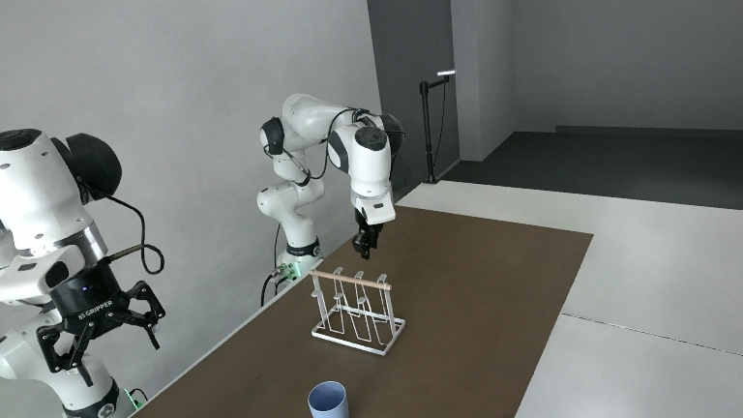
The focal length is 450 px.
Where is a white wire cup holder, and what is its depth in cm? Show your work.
Location: (368, 283)
Endpoints: (349, 346), (361, 270)
Apparent size = sqrt((361 - 349)^2 + (346 - 270)^2) = 77 px
True size: about 19.9 cm
Depth = focal length * true size / apparent size = 450 * 19.9 / 77 = 116.3 cm
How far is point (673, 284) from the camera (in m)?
1.246
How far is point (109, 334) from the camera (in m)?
1.615
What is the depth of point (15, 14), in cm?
127.7
